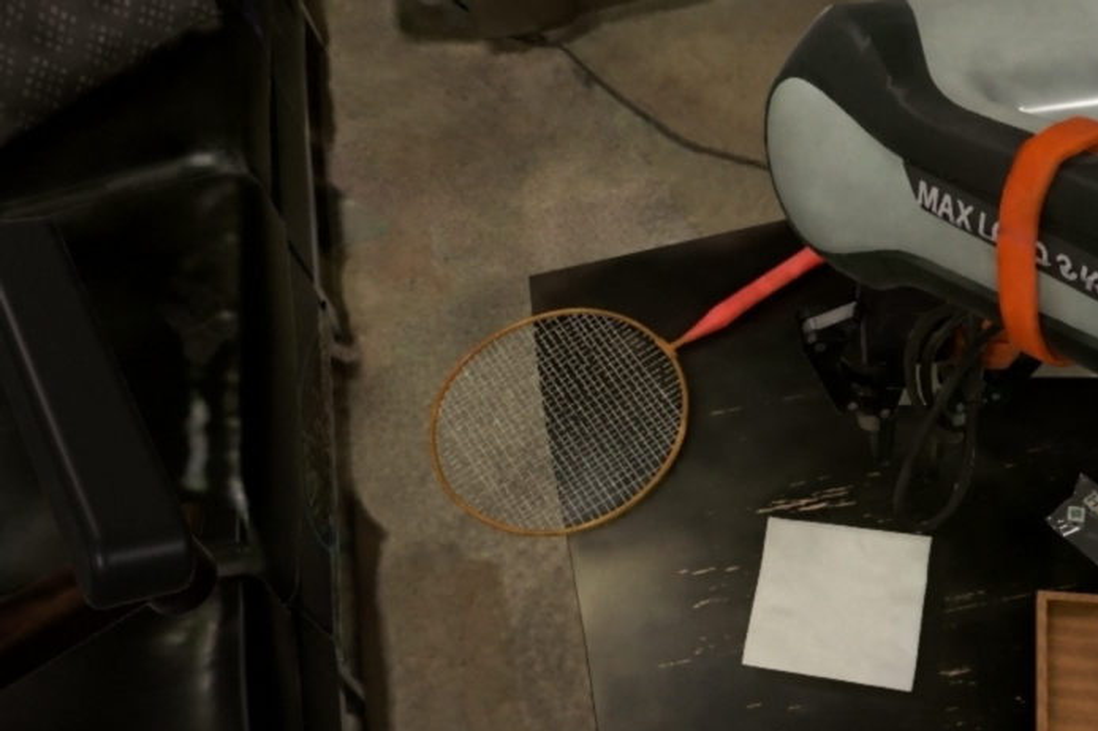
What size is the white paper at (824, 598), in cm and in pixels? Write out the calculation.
Physical size ≈ 16.6 cm
Edges: (756, 587), (922, 614)
Size in the image = sqrt((922 - 756)^2 + (614 - 587)^2) = 168 px
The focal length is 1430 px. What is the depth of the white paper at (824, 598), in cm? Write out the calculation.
Distance from the camera = focal length * physical size / size in the image = 1430 * 16.6 / 168 = 141.3 cm
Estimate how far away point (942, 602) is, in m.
1.41
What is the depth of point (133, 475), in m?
0.47
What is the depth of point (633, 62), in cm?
243.7
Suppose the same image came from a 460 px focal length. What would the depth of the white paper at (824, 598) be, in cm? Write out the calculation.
Distance from the camera = focal length * physical size / size in the image = 460 * 16.6 / 168 = 45.5 cm
